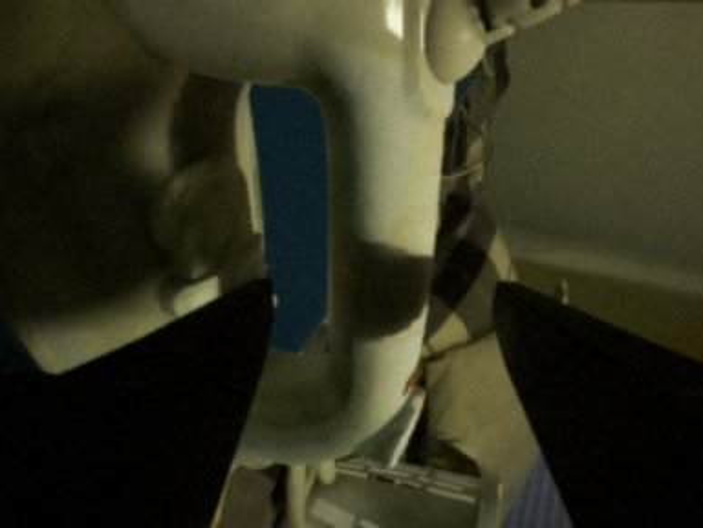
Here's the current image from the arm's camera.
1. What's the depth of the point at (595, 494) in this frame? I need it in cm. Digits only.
7.0
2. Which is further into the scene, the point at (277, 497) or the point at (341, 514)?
point at (341, 514)
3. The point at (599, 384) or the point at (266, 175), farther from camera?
point at (266, 175)
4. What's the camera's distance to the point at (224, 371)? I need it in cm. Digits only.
7.7
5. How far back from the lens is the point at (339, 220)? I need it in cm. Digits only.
9.9
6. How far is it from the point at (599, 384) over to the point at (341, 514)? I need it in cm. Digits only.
87.9
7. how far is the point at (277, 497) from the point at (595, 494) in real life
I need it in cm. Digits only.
61.1
